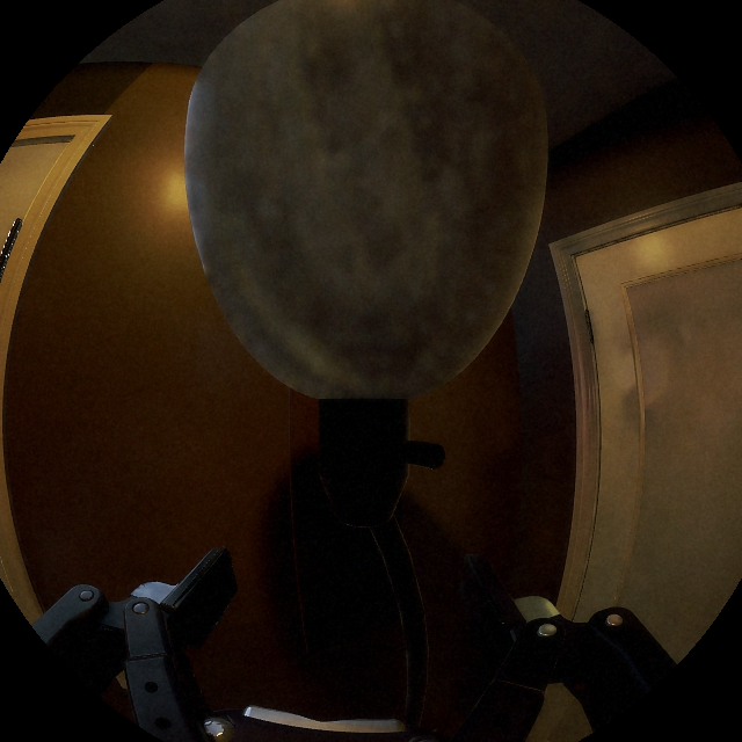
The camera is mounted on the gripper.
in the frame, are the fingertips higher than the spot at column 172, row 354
No.
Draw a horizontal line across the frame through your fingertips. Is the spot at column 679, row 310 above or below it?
In the frame, the spot at column 679, row 310 is above the fingertips.
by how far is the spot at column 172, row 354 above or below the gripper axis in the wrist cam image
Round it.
Should be 10 cm up.
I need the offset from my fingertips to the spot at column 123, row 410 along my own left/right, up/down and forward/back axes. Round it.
30 cm left, 3 cm up and 18 cm forward to get there.
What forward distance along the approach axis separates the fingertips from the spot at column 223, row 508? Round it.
23 cm ahead.
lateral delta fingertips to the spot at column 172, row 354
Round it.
Roughly 25 cm left.
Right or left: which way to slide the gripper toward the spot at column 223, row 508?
Easy: left.
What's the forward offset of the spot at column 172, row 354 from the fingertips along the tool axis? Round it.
22 cm in the pointing direction.
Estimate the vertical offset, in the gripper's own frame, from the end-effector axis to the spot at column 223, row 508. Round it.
In the gripper frame, the vertical correction needed to align with the spot at column 223, row 508 is 11 cm down.
